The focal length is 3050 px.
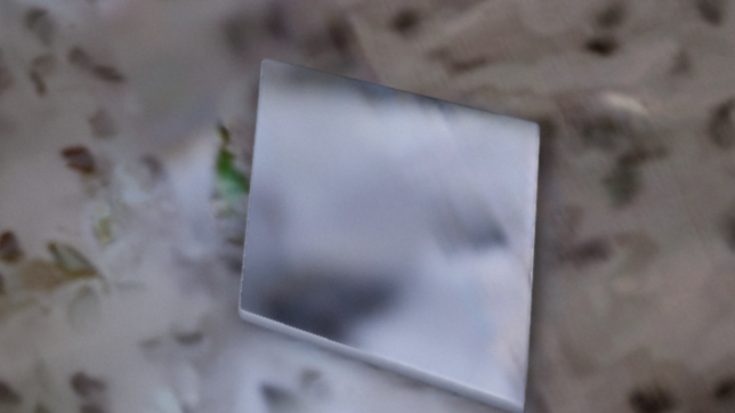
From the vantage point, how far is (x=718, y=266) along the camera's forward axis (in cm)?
51.6

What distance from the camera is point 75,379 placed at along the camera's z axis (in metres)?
0.503

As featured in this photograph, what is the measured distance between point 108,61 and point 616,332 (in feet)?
0.343

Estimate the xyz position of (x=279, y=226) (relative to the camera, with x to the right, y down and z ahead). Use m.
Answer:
(-0.015, 0.003, 0.516)

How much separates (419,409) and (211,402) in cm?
3.4

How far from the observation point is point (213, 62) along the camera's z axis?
0.541m

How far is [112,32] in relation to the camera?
545 millimetres

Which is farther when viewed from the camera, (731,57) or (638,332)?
(731,57)

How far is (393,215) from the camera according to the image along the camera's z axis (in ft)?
1.696

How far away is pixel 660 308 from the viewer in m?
0.511

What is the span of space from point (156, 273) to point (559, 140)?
0.075m

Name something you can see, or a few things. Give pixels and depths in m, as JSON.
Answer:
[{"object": "white card", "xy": [422, 268], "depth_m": 0.511}]

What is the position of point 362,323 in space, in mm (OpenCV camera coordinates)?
(-1, 19, 504)

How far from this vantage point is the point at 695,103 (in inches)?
21.12

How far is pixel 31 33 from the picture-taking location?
54.5 cm

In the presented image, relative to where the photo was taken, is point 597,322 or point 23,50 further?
point 23,50

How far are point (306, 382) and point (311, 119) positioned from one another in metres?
0.051
